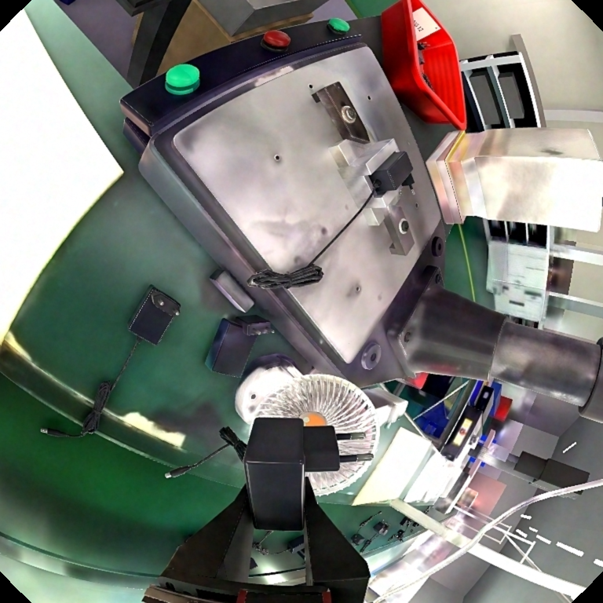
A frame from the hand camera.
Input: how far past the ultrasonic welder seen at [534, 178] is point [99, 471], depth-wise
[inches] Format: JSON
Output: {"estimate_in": 4.4}
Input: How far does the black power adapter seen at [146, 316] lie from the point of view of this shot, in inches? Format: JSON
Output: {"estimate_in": 10.2}
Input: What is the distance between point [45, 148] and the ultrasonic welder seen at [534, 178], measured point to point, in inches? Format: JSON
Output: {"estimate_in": 17.6}
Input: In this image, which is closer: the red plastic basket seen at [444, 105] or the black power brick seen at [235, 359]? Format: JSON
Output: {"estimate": "black power brick"}
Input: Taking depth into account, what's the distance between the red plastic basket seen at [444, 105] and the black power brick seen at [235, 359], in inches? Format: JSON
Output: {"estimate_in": 24.1}
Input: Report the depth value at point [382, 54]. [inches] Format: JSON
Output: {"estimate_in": 16.9}
